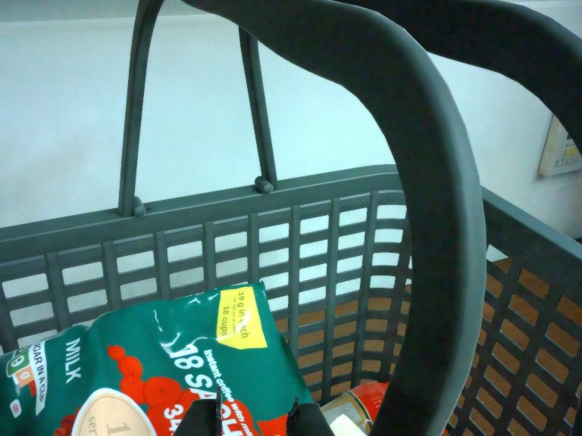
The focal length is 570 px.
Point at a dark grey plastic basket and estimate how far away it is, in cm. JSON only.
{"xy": [305, 37], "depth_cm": 16.9}
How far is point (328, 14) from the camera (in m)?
0.16
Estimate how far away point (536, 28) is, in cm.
16.0
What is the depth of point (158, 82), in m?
0.52
